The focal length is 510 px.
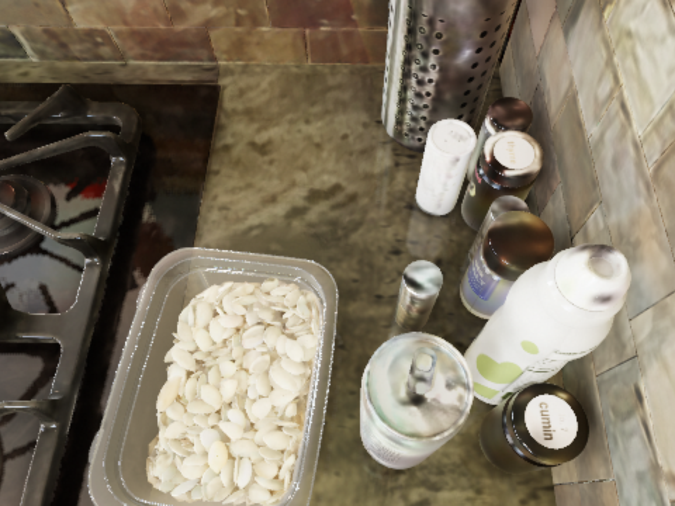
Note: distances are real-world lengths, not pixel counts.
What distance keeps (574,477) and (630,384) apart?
10.1cm

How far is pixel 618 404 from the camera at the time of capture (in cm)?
28.4

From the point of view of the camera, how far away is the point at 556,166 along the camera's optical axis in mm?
387

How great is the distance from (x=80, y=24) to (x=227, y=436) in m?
0.436

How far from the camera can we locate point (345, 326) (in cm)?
43.0

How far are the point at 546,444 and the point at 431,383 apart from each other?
100 mm

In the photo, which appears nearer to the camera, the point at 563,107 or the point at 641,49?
the point at 641,49

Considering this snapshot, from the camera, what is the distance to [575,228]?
34.8 cm

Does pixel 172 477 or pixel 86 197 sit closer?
pixel 172 477

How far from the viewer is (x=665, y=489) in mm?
238

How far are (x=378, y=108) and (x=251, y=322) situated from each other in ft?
0.895

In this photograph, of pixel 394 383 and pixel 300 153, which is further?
pixel 300 153

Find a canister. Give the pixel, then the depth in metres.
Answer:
[414,375], 0.258 metres

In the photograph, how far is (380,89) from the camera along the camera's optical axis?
54.6cm

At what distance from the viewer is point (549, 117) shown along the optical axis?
1.326 feet

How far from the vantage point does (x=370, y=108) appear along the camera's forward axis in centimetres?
53.4

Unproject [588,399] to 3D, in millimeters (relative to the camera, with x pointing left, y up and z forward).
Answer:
(-157, -92, 320)

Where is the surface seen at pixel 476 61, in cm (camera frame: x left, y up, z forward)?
(-11.0, 15.2, 40.5)
